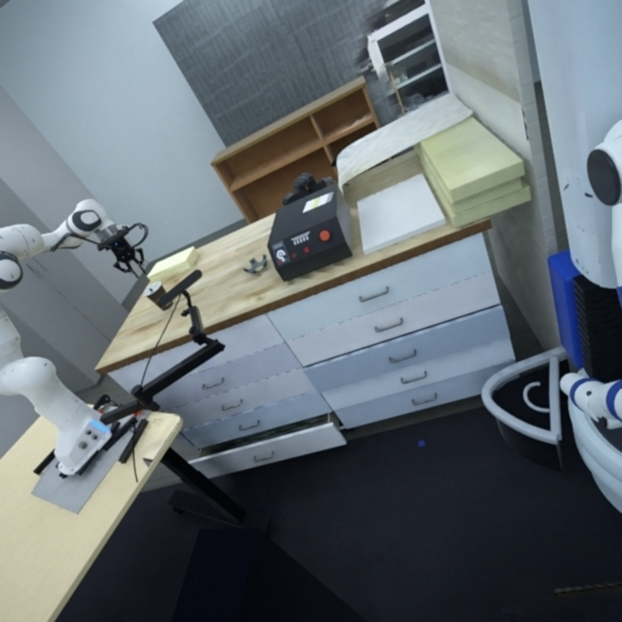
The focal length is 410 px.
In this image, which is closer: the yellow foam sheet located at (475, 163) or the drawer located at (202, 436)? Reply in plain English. It looks like the yellow foam sheet is nearer.
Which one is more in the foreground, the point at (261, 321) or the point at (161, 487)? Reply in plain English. The point at (261, 321), it seems.
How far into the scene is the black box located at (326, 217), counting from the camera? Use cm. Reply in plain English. 137 cm or so.
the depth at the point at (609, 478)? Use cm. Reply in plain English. Its depth is about 115 cm.
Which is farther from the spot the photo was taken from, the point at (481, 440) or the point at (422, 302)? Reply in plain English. The point at (481, 440), it's more distant.
